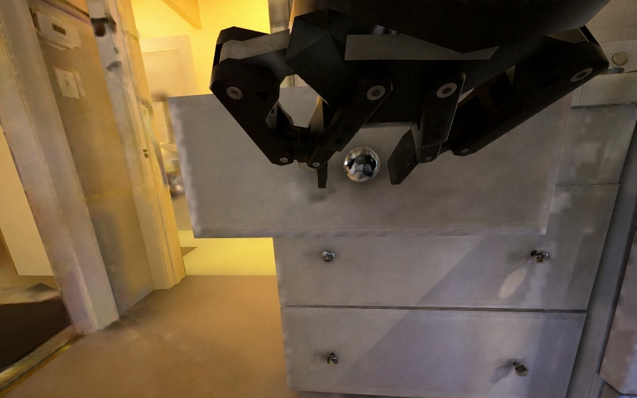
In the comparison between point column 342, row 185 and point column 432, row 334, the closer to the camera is point column 342, row 185.
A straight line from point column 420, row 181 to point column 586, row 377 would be 79 centimetres long.
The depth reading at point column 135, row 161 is 115 centimetres.
